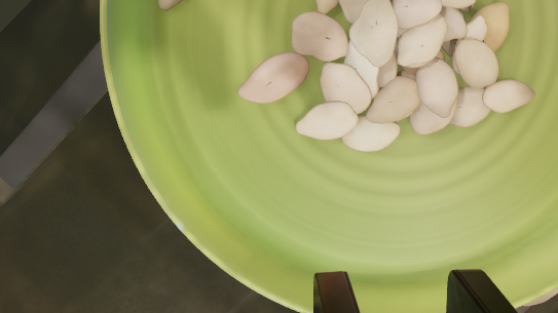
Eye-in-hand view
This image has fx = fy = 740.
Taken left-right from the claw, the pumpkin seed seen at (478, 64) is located 4 cm to the right.
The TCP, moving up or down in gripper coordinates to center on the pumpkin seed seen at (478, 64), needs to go 4 cm up.
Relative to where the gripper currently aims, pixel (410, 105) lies 2 cm to the right and 3 cm up.
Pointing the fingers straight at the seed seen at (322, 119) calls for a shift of 1 cm to the left and 3 cm up.
